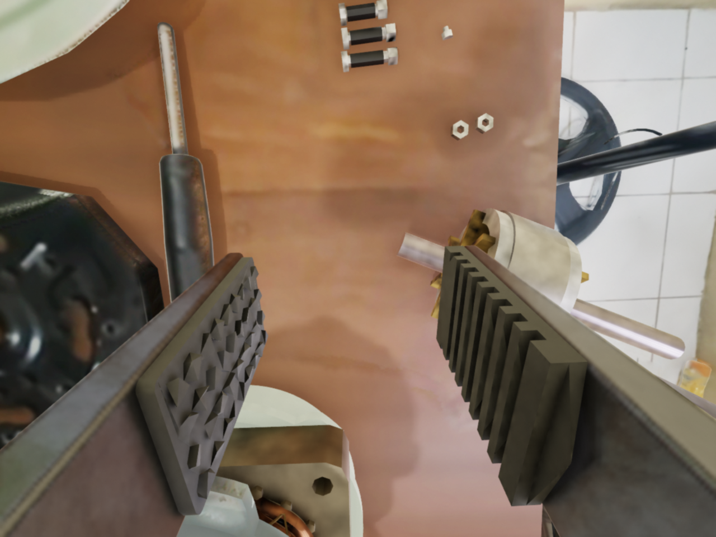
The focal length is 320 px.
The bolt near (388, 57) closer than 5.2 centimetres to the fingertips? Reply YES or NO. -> NO
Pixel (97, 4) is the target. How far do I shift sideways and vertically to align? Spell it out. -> left nine centimetres, up eight centimetres
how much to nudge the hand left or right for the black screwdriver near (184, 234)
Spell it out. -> left seven centimetres
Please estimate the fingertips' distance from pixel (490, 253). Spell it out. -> six centimetres
